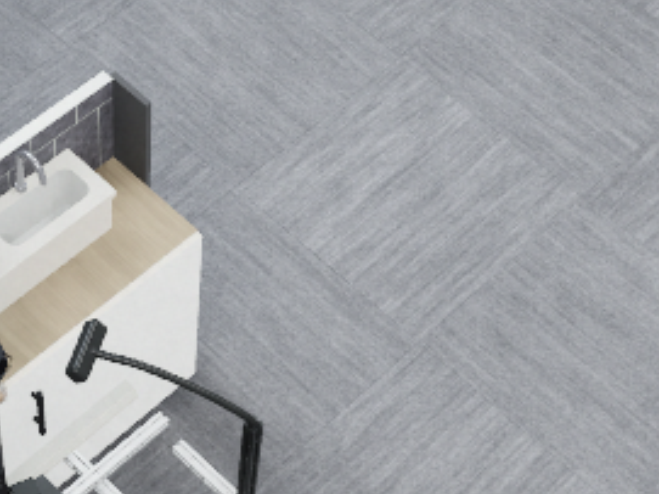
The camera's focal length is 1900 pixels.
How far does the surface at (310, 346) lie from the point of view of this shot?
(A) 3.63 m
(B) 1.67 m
(A) 3.63 m
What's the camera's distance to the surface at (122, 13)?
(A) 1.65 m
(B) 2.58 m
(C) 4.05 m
(C) 4.05 m
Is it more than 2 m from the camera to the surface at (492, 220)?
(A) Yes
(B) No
(A) Yes
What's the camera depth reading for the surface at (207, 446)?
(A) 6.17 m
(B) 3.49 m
(B) 3.49 m
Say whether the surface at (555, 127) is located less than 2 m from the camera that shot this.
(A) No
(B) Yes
(A) No
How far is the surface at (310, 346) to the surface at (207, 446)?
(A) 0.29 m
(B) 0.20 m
(A) 0.29 m
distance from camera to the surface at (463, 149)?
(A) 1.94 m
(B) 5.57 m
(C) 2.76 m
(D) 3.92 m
(D) 3.92 m
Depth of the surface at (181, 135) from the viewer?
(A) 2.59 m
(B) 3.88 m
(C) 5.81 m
(B) 3.88 m
